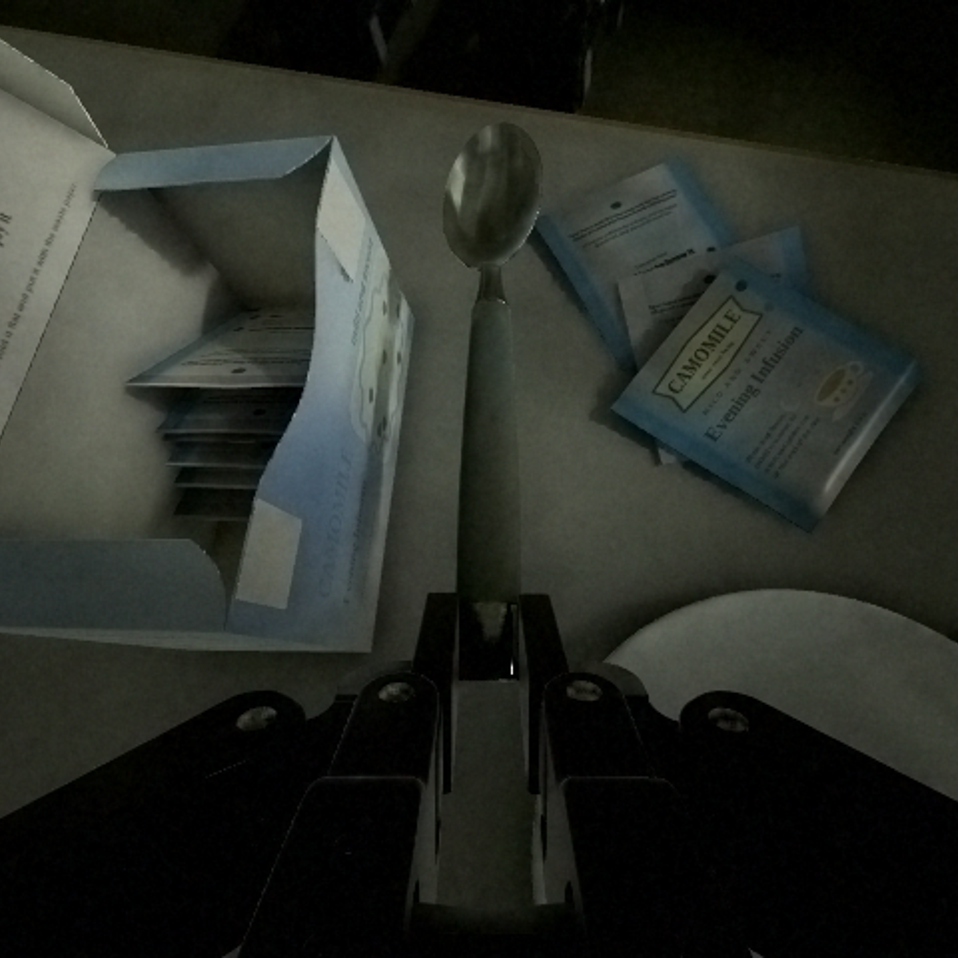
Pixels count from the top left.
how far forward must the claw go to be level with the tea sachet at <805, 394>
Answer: 2.6 inches
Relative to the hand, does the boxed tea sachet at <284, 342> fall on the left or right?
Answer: Left
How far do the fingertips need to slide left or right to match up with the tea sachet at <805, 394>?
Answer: Right by 4.2 inches
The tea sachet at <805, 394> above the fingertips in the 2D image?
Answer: Yes
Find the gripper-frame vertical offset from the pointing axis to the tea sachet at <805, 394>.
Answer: Up by 2.0 inches
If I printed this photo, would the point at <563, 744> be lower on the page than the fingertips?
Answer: Yes
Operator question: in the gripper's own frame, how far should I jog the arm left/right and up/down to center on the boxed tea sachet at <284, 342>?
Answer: Left by 2.5 inches; up by 2.7 inches
